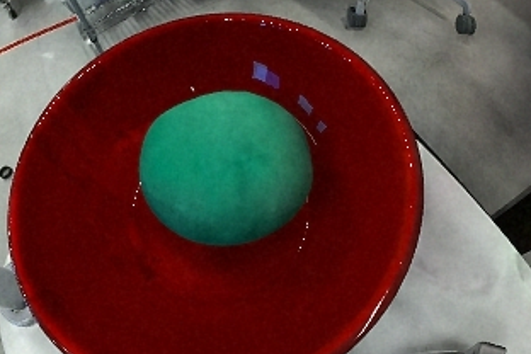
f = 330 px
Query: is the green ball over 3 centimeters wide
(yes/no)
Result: yes
